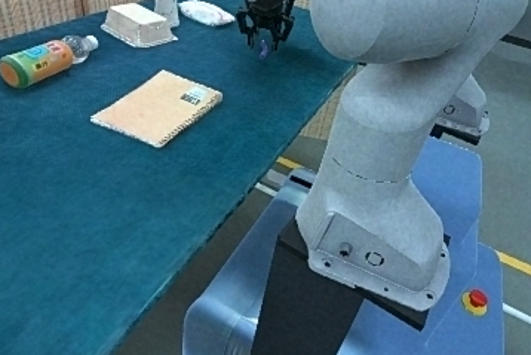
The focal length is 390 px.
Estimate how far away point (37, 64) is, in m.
0.733
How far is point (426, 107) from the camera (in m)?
0.407
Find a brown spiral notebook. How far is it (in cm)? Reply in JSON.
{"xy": [135, 113], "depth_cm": 71.6}
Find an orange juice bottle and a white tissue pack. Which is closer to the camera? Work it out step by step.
Orange juice bottle: pixel (45, 58), depth ≈ 74.7 cm
White tissue pack: pixel (196, 14), depth ≈ 116.2 cm
Comparison: 74.7 < 116.2
Answer: orange juice bottle
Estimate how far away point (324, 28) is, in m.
0.330
